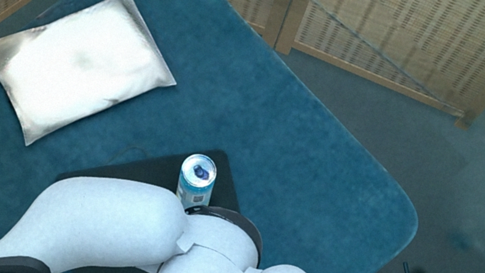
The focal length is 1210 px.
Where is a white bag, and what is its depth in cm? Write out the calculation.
Position in the image: (118, 44)
Opposite edges: (7, 93), (151, 34)
Size in pixels = sqrt((151 - 7)^2 + (93 - 34)^2) = 156 px
Real size ≈ 26.8 cm
Distance from the camera = focal length * real size / size in pixels = 1210 * 26.8 / 156 = 207.9 cm
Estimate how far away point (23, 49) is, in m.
2.035
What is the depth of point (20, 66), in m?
2.020
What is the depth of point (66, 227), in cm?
146.7
